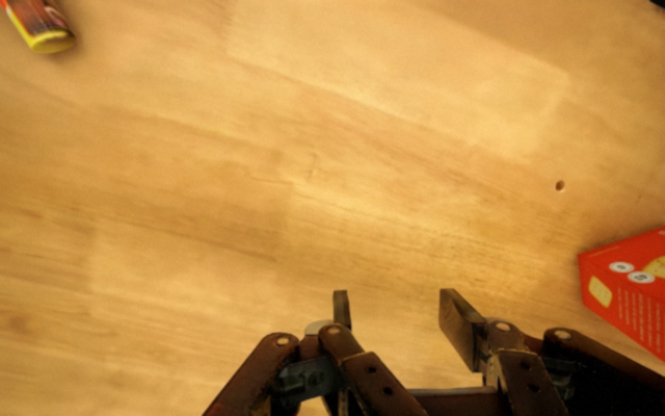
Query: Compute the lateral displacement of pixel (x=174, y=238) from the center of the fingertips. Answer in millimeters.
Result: left 163
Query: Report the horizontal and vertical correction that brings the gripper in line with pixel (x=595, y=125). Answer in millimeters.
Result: right 196 / up 104
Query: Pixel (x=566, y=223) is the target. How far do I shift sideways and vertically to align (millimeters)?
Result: right 190 / up 16
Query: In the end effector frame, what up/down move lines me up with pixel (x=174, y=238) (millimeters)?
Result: up 8
